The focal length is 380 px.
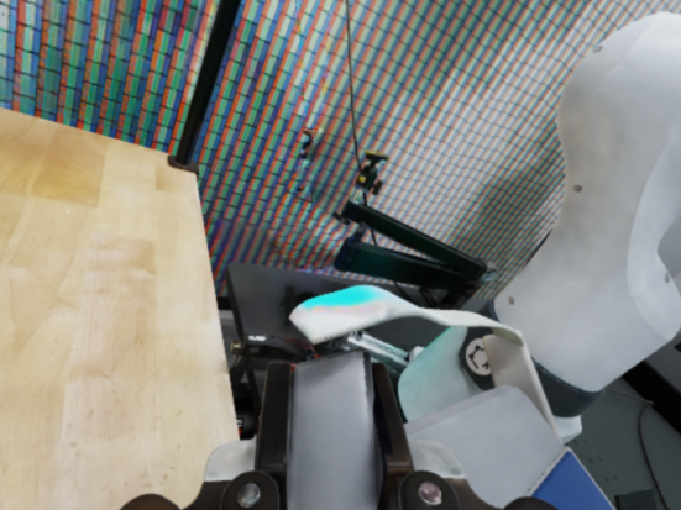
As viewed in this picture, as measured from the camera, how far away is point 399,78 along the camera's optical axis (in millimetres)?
1097

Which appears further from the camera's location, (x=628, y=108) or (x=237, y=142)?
(x=237, y=142)

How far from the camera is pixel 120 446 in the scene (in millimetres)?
292

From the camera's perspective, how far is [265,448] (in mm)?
89

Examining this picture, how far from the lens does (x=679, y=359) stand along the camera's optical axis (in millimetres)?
971

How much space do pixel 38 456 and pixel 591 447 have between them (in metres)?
0.679

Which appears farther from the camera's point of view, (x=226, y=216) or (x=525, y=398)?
(x=226, y=216)

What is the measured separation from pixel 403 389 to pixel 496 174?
4.148 ft

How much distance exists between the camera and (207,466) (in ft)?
0.286

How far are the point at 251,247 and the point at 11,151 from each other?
0.773 metres

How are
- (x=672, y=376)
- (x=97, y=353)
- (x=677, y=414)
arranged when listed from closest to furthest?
1. (x=97, y=353)
2. (x=677, y=414)
3. (x=672, y=376)

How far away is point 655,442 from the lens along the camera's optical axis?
72.5 cm

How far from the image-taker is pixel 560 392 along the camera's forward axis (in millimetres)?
333

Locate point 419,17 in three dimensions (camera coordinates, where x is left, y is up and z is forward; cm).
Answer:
(-19.6, 60.9, 101.8)

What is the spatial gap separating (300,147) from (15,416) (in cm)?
94.1

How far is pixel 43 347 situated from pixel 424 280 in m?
0.518

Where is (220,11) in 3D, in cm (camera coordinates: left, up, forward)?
(17.9, 36.0, 55.4)

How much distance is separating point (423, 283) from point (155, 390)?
0.440 metres

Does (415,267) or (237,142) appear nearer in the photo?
(415,267)

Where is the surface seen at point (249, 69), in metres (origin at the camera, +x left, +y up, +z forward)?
(0.225, 0.448, 0.912)

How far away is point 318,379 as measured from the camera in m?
0.108

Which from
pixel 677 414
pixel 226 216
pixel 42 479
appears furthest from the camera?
pixel 226 216

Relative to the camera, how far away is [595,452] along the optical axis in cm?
58.7
